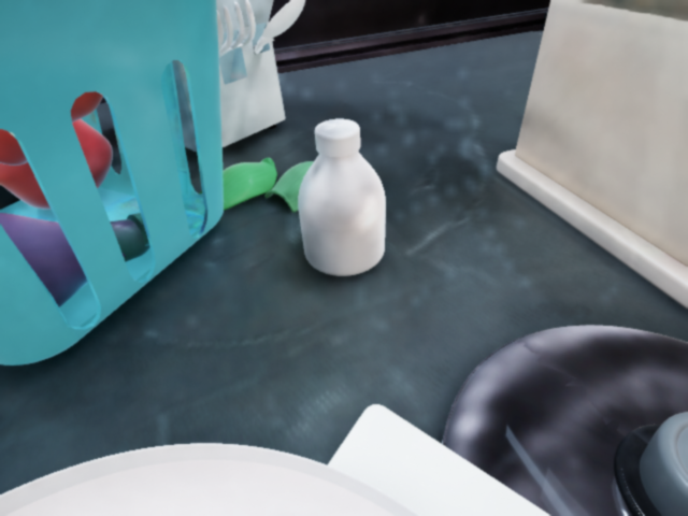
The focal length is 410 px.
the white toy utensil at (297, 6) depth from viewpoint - 220 millimetres
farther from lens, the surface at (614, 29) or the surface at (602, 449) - The surface at (614, 29)
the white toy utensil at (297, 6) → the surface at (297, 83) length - 173 millimetres
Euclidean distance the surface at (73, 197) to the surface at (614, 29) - 204 millimetres
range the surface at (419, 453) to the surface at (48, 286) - 139 millimetres
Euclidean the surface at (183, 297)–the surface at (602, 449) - 154 millimetres
